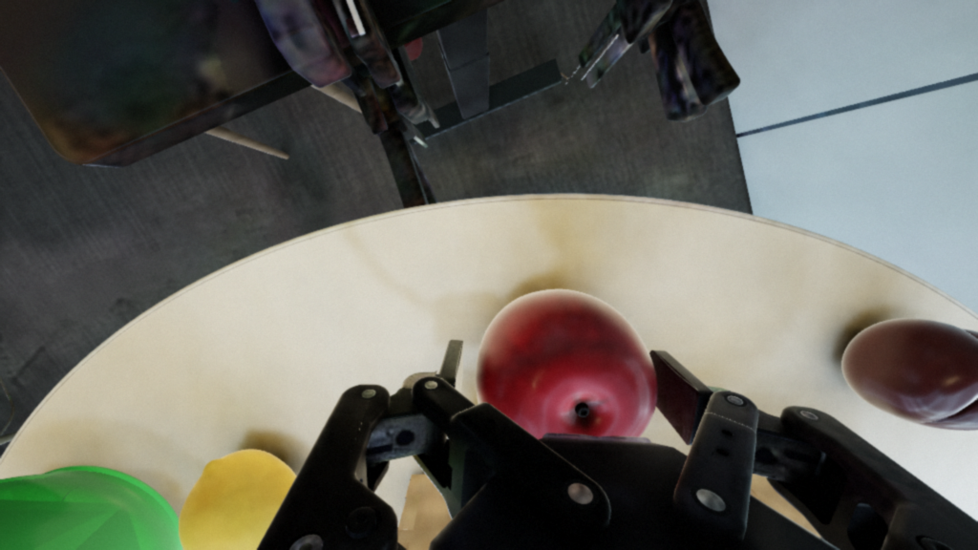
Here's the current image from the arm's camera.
1. distance camera point (130,414)
In cm, please.
20.5
2. If the end effector travels 5 centimetres straight along where it's pointed, does it stop short of point (379,225)?
no
3. How far is point (229,433) from where the fingertips are? In cm, please.
20.4
4. Should you shift left or right to be lined up with point (379,225)?
left
5. In order to align with point (130,414), should the arm translate left or right?
left
6. Looking at the wrist camera feed, what's the up/down separation between point (130,414) and the gripper's pointing line? In cm, please. Positive means down.
+5.4
